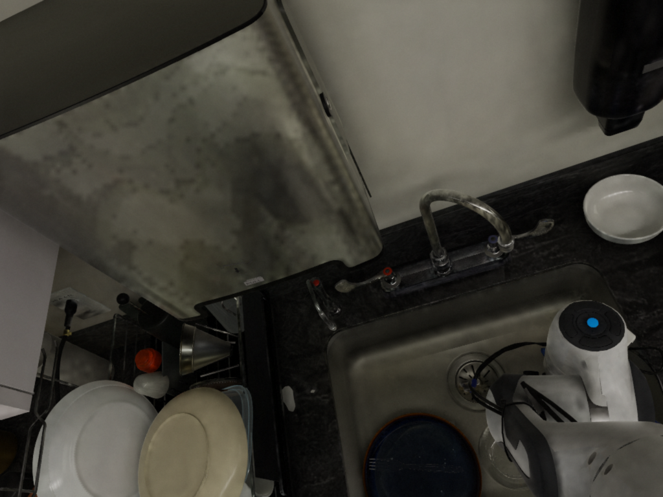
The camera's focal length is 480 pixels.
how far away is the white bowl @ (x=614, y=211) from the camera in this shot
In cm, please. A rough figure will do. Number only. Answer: 89
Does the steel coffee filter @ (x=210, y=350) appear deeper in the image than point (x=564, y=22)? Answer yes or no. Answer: Yes.
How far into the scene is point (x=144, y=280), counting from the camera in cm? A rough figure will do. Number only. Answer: 59
